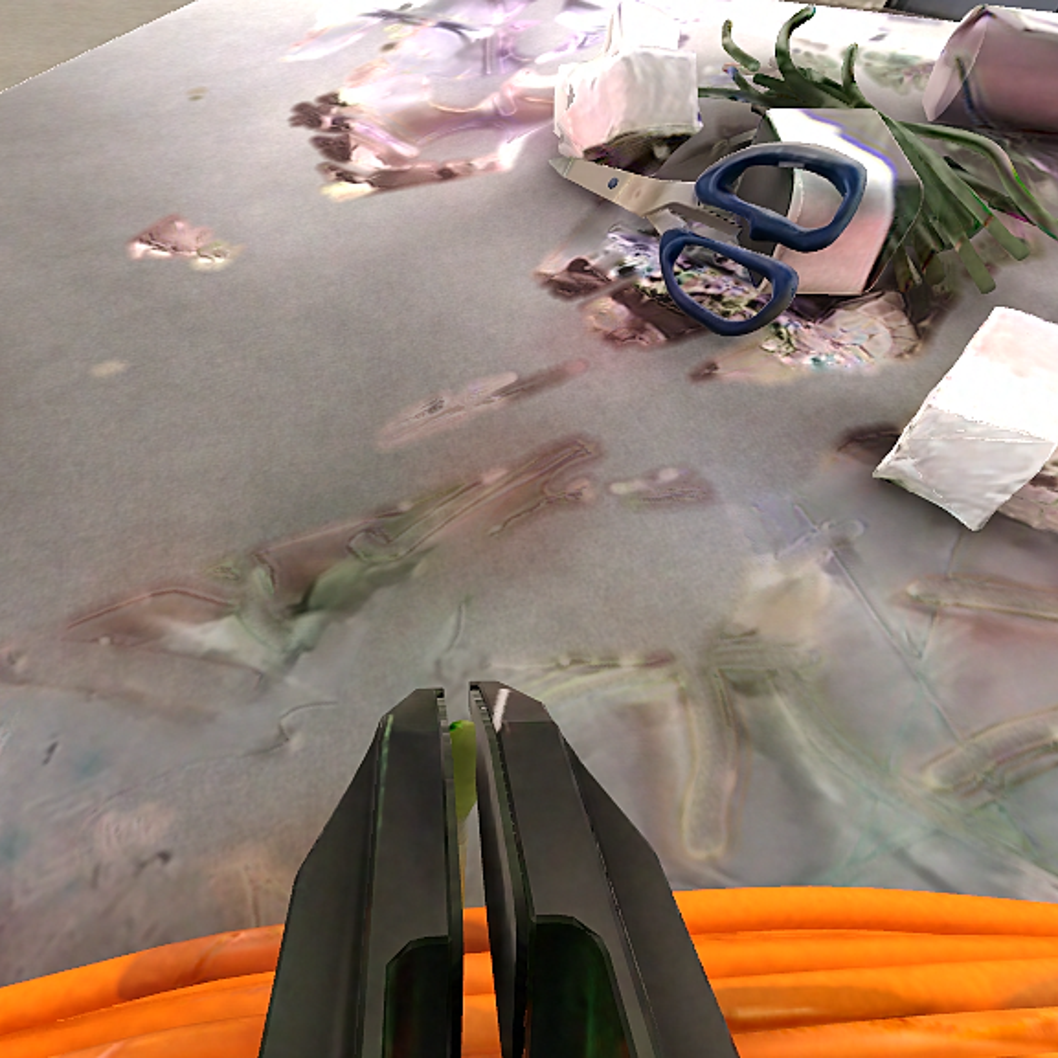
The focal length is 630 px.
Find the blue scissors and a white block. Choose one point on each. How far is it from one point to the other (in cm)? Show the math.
Blue scissors: pixel (634, 197), depth: about 32.4 cm
White block: pixel (658, 96), depth: about 32.2 cm
Offset across the image: about 5.1 cm
Depth offset = 32.4 - 32.2 = 0.2 cm
Distance = sqrt(offset across the image^2 + depth offset^2) = sqrt(5.1^2 + 0.2^2) = 5.1 cm
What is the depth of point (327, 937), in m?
0.057
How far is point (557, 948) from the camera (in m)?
0.051
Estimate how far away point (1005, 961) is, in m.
0.116
